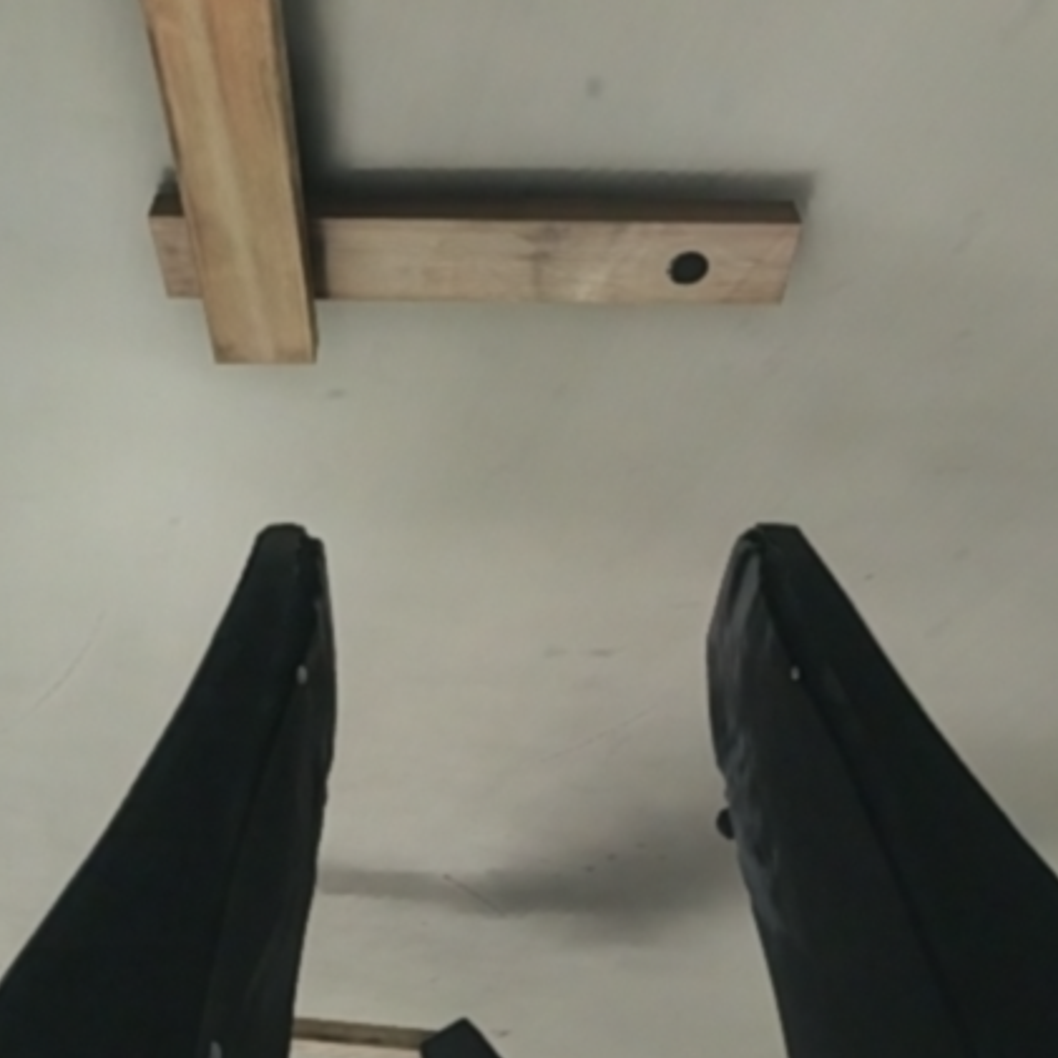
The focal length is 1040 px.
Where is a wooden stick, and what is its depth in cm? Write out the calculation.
Position in the image: (621, 252)
Opposite edges: (550, 303), (551, 198)
Size in pixels = sqrt((551 - 550)^2 + (303 - 198)^2) = 105 px
Real size ≈ 1.9 cm
Depth = focal length * real size / size in pixels = 1040 * 1.9 / 105 = 18.8 cm
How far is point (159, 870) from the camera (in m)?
0.069
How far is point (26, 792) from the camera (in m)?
0.337
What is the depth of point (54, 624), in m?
0.270
